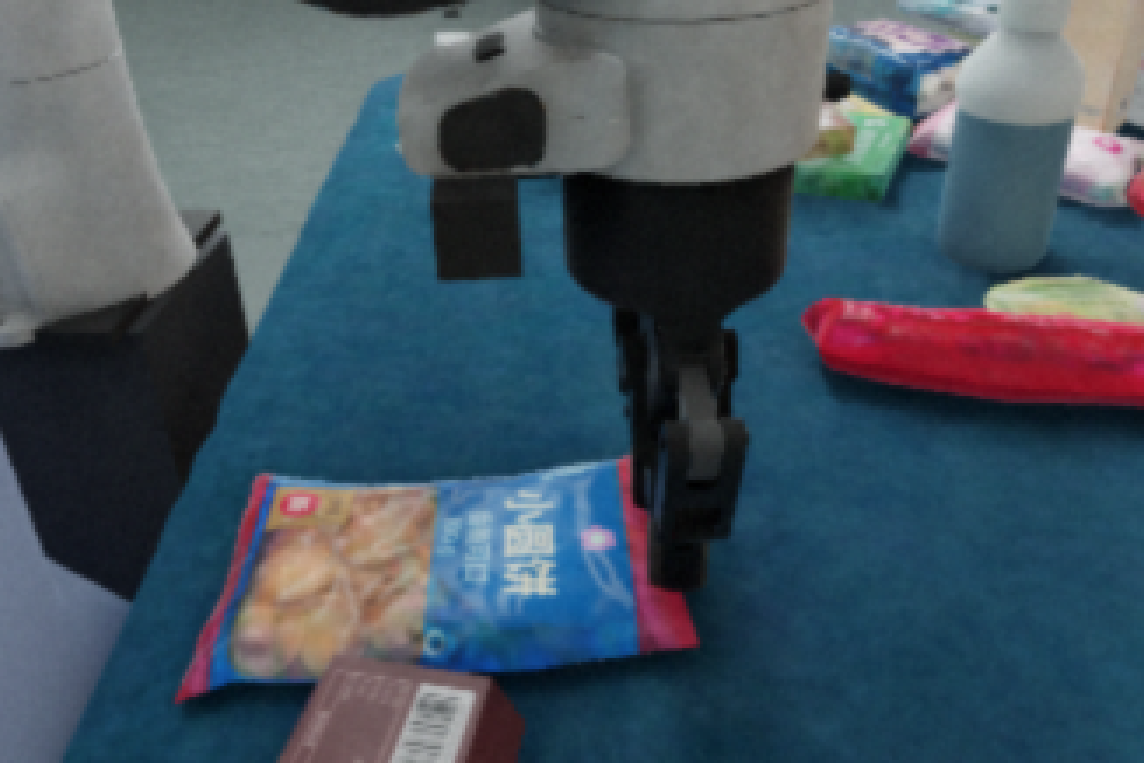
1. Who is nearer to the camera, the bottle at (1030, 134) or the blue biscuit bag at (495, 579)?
the blue biscuit bag
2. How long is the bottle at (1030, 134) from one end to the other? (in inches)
5.5 inches
